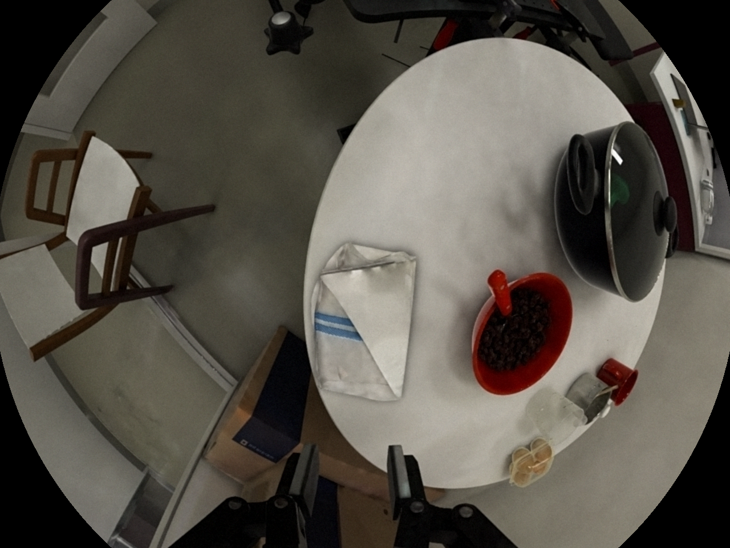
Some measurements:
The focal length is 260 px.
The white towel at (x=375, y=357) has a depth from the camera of 29 centimetres.
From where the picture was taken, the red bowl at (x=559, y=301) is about 27 centimetres away.
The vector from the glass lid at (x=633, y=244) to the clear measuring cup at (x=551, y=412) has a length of 28 centimetres.
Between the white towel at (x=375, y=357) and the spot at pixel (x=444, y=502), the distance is 90 centimetres.
